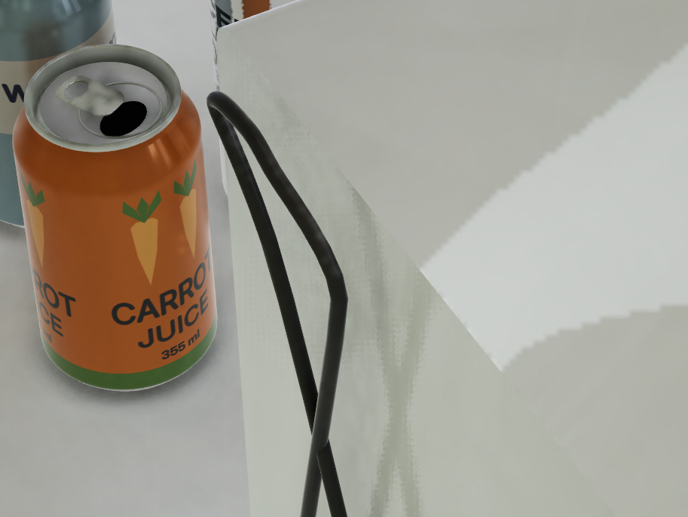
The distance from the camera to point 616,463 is 59.0 cm.
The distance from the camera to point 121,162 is 95.6 cm.
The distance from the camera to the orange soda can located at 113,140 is 95.8 cm.
